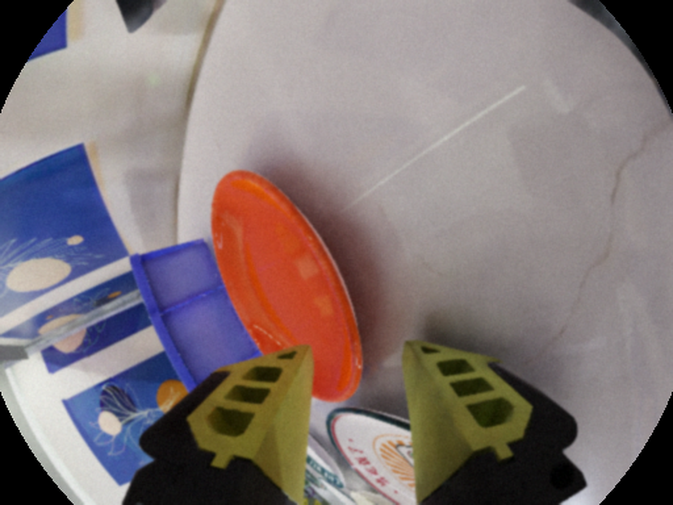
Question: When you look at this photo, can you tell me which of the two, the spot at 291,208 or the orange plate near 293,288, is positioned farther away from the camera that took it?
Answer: the orange plate near 293,288

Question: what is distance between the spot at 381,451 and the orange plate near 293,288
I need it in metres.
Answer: 0.143 m

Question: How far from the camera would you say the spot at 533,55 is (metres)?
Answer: 0.035 m

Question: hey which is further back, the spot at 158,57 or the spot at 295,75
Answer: the spot at 158,57

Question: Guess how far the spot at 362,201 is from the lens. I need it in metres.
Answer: 0.094 m

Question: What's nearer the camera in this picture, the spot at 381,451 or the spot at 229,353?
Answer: the spot at 381,451

